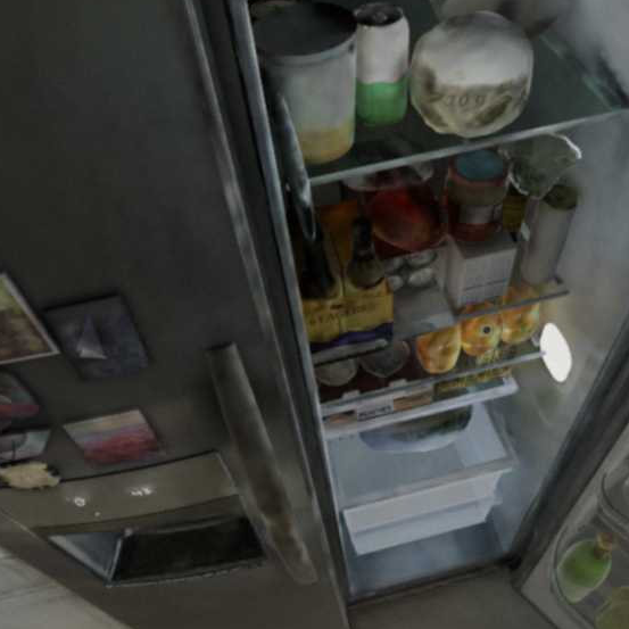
Question: What's the range from the camera to the spot at pixel (330, 532) in centimetres? A rough figure will do.
Answer: Around 120 centimeters.

Question: How far off is the round pack @ (462, 63) from whoever took this picture in centimetres? A rough figure will do.
Answer: Around 60 centimeters.

Question: Find how much deeper the spot at pixel (234, 603) is than the spot at pixel (9, 543) in this image. I need it in centimetres. A rough figure will do.
Answer: Around 29 centimeters.

Question: Is the spot at pixel (532, 618) more than 300 centimeters from where the picture was taken?
Answer: No.

Question: Please tell me whether the spot at pixel (375, 494) or the spot at pixel (294, 214) is farther from the camera.
Answer: The spot at pixel (375, 494).

